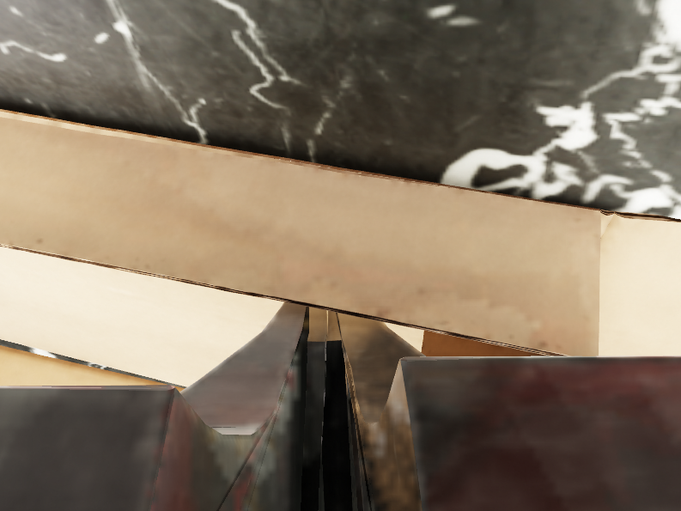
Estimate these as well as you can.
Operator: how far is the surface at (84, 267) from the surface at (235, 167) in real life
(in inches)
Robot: Around 3.0 inches
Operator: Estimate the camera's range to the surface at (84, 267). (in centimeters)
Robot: Around 18.5 centimeters
